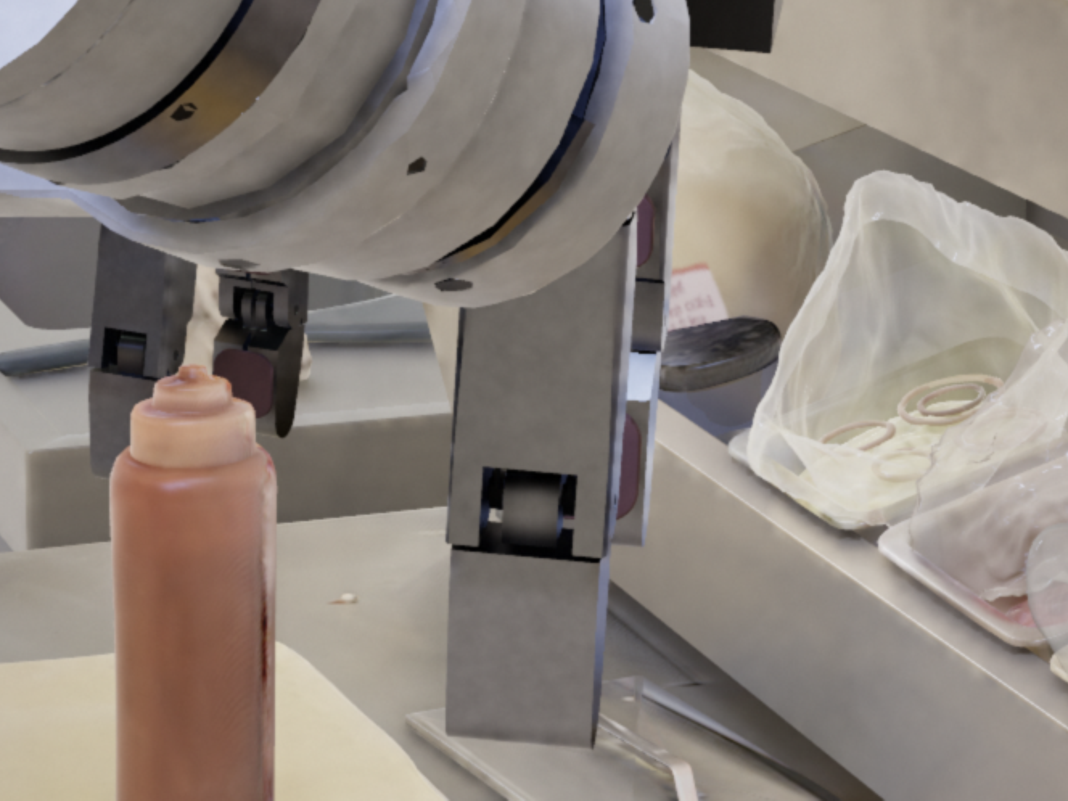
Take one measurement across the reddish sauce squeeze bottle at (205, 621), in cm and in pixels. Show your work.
Real size ≈ 6.8 cm
Endpoints: (114, 621), (275, 621)
Size in pixels = 275 − 114 = 161 px
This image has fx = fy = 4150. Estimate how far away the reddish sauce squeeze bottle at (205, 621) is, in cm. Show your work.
Depth = focal length × real size ÷ size in pixels = 4150 × 6.8 ÷ 161 = 175.3 cm
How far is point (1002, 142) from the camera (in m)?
1.724
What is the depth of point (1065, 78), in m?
1.647
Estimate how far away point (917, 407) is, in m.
2.001
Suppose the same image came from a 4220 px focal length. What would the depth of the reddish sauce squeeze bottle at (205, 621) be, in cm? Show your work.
Depth = focal length × real size ÷ size in pixels = 4220 × 6.8 ÷ 161 = 178.2 cm
